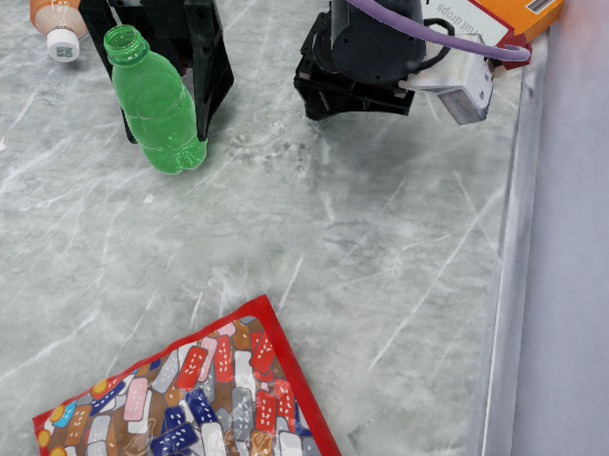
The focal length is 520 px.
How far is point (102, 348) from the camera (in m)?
0.432
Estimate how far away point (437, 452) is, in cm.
38.5
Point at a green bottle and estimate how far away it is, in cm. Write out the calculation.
Pixel: (167, 143)
Edge pixels: (123, 110), (184, 85)
Span in the image = sqrt((184 - 123)^2 + (110 - 85)^2) = 66 px
True span ≈ 5.3 cm
Depth = focal length * true span / span in the image = 520 * 5.3 / 66 = 41.8 cm
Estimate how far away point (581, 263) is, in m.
0.341
